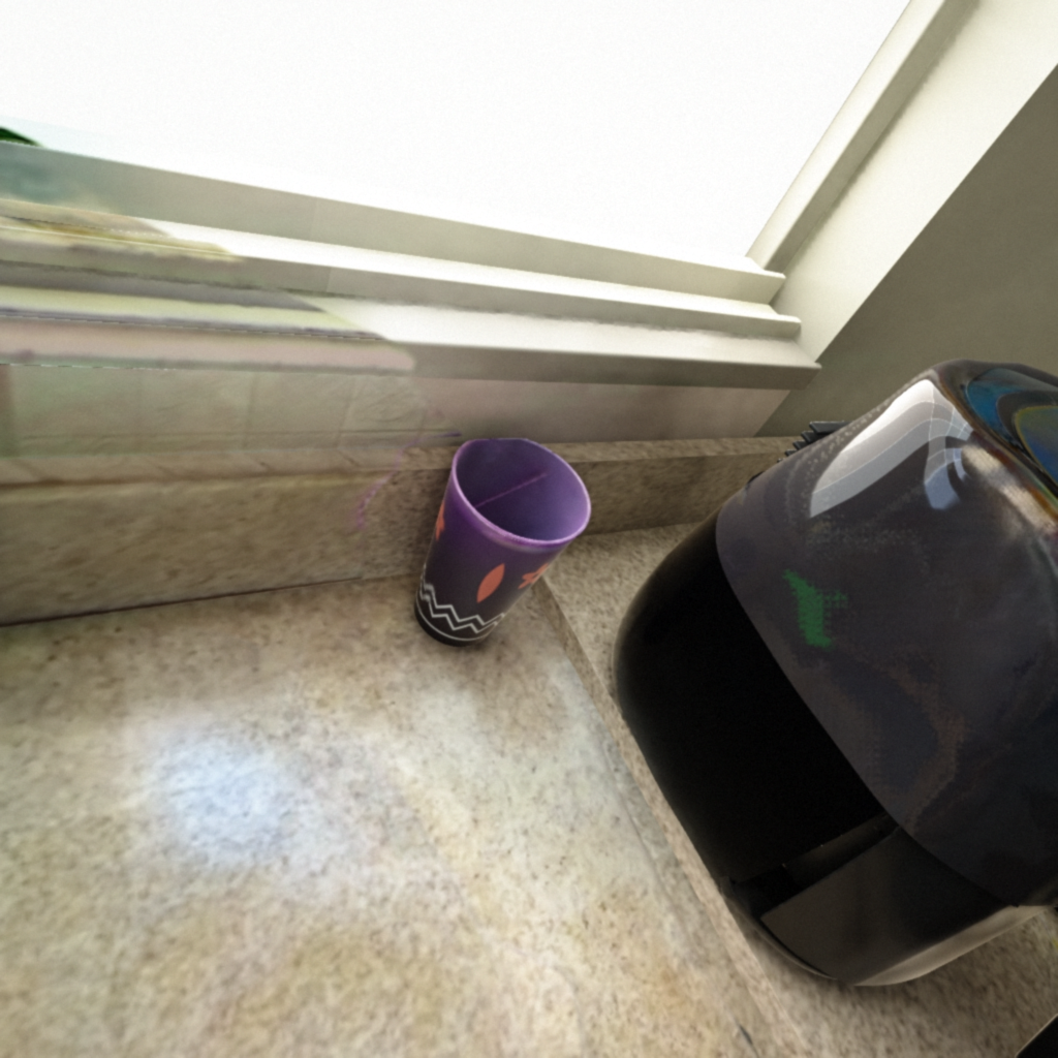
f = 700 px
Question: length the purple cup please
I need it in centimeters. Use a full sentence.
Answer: Physically, the purple cup is about 14.7 centimetres in length.

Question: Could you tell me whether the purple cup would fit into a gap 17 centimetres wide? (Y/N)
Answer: Y

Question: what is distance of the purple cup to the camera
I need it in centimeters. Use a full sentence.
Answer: The purple cup has a depth from the camera of 47.7 centimetres.

